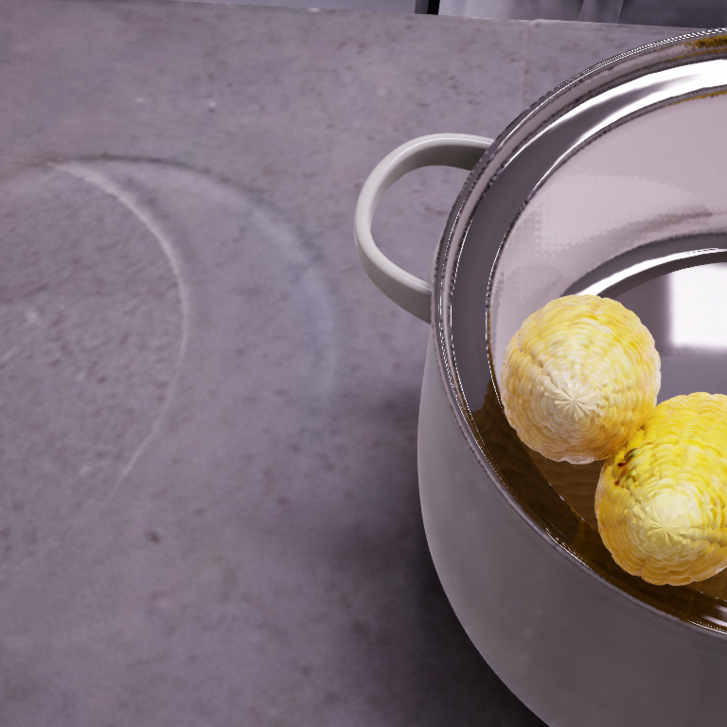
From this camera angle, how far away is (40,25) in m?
0.867

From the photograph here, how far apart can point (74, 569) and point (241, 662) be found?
74 mm

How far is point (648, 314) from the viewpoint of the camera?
28.09 inches

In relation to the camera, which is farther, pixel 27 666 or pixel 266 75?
pixel 266 75

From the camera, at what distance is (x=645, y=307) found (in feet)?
2.348

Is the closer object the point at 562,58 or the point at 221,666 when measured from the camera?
the point at 221,666

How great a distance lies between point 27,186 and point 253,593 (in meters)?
0.219

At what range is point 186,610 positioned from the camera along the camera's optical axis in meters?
0.702

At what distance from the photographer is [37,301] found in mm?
781

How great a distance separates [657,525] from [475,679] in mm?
221

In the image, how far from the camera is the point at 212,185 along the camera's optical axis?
2.668 feet

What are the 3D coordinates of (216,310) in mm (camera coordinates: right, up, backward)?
(-60, 22, -777)

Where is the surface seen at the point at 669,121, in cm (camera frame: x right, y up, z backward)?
(10.8, 8.5, -67.4)

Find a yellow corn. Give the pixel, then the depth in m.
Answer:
(564,388), 0.508 m

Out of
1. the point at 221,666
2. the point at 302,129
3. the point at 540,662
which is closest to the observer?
the point at 540,662

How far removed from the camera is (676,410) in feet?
1.849

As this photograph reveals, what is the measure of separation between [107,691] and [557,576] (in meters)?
0.196

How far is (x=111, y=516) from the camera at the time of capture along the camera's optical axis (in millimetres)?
725
